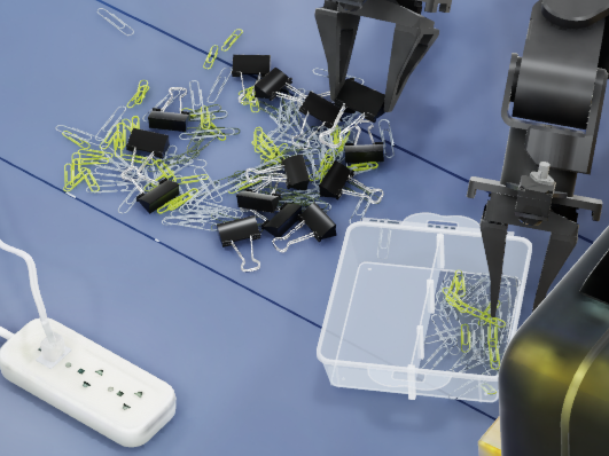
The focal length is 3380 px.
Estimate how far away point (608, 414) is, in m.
2.127
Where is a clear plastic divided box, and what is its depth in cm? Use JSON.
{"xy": [401, 262], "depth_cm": 270.8}
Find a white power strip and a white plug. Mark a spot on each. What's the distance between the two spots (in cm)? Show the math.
White power strip: at (122, 408), depth ≈ 258.3 cm
White plug: at (54, 351), depth ≈ 261.0 cm
Offset across the image ≈ 6.9 cm
Depth offset = 261.0 - 258.3 = 2.7 cm
Total distance = √(offset across the image² + depth offset²) = √(6.9² + 2.7²) = 7.4 cm
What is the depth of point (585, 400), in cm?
213.3
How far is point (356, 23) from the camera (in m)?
2.779
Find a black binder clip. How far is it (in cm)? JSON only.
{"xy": [358, 97], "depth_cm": 275.3}
